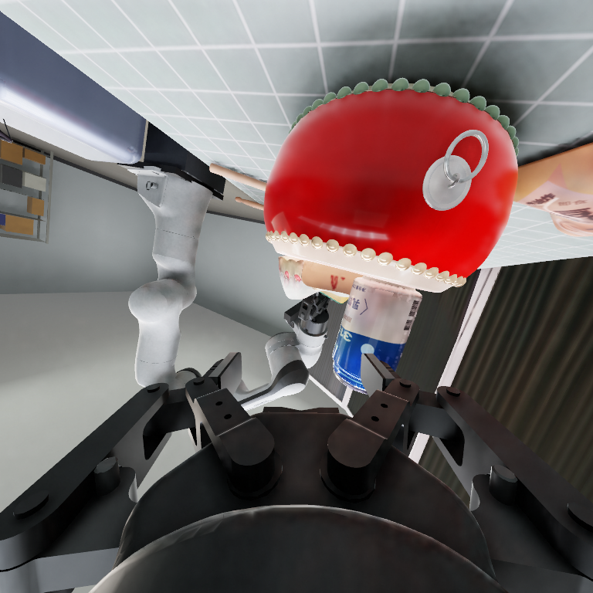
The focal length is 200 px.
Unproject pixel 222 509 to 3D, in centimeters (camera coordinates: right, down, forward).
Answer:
(-1.7, 5.0, 4.7)

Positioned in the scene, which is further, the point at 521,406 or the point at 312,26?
the point at 521,406

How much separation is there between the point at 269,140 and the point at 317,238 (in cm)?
19.5

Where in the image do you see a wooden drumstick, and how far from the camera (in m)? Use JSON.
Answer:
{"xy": [253, 181], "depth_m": 0.397}

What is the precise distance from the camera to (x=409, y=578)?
0.066ft

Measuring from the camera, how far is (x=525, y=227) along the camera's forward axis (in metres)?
0.312

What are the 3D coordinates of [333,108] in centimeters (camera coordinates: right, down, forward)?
(2.7, -13.4, 14.4)

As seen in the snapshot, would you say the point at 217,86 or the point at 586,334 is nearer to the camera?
the point at 217,86

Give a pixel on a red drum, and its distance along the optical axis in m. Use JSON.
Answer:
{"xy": [401, 190], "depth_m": 0.126}

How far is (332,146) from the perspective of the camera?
5.43 inches

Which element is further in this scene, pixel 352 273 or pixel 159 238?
pixel 159 238

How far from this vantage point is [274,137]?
0.250m

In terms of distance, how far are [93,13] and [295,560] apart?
0.314 m

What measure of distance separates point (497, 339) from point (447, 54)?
85.5cm

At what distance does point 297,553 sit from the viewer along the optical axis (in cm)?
2.1

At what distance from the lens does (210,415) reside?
0.070 meters

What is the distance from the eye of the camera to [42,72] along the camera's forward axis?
297mm

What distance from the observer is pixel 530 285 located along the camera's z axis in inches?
24.58

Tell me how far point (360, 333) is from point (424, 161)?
5.34 inches
